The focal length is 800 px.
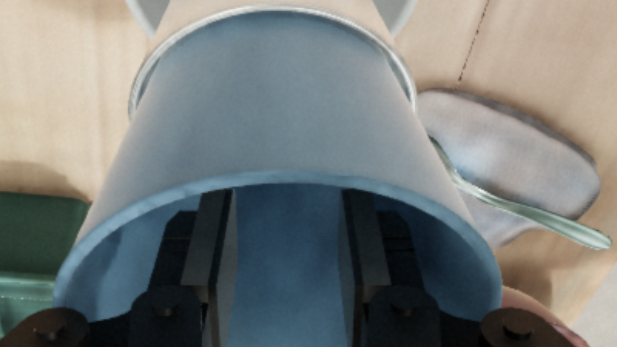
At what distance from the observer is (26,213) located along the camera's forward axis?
1.449ft

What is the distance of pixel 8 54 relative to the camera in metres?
0.390

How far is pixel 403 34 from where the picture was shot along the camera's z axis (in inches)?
15.34

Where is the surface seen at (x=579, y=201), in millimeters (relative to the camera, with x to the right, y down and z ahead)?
(152, 16, 452)

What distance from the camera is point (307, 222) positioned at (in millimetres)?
204

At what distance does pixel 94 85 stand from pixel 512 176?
0.735 feet

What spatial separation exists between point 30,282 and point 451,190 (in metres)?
0.306

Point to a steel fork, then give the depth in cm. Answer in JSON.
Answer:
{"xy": [602, 241], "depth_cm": 46.8}

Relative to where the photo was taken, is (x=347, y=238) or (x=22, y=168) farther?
(x=22, y=168)

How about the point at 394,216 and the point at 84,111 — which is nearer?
the point at 394,216

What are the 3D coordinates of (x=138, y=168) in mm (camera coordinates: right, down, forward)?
(-29, -1, 134)

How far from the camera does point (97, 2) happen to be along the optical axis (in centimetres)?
37.0

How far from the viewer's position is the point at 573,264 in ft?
1.736

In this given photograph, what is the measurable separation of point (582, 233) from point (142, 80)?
352mm

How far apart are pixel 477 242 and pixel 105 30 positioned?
28.8 centimetres

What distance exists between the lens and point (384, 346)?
0.130 metres

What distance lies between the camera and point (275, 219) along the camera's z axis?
0.206m

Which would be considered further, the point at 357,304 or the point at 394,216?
the point at 394,216
